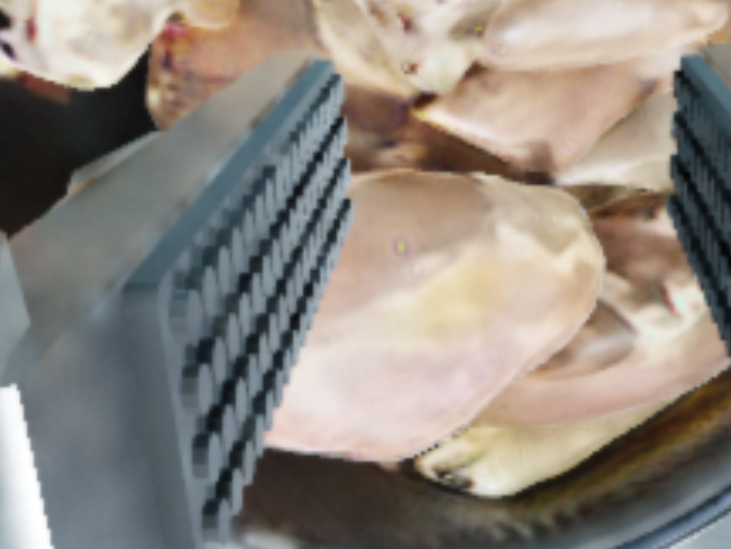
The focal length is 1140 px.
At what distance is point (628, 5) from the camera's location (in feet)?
0.906

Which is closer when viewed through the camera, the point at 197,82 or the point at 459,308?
the point at 459,308

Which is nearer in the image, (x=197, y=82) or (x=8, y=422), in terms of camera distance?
(x=8, y=422)

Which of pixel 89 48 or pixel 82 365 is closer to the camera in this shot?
pixel 82 365

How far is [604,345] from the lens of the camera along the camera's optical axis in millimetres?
285

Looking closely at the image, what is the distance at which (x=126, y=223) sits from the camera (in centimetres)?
7.4

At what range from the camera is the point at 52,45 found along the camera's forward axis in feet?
0.844

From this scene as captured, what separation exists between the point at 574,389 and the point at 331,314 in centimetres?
7.9

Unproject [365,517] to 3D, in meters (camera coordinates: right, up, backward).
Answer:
(0.000, -0.067, -0.317)

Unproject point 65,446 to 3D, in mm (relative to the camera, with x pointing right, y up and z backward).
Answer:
(-14, -8, -57)

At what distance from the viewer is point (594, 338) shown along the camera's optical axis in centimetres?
28.5

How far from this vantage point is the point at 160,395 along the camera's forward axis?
68mm

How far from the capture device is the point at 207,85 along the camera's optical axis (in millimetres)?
288

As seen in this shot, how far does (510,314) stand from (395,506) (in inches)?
3.18

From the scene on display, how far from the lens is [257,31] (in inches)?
11.16

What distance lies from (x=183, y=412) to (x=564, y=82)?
24.0 cm

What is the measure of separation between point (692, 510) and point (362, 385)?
11.8 cm
